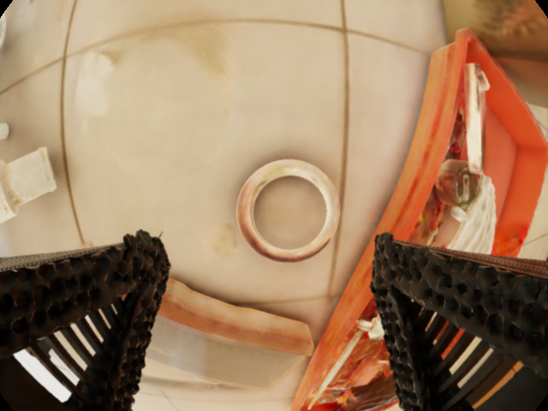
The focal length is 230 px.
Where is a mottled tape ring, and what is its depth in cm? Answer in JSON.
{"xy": [255, 241], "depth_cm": 12.2}
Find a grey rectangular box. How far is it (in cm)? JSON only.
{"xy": [193, 341], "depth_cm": 14.4}
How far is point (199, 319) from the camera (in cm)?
13.8
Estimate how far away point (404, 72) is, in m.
0.126
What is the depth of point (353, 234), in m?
0.161
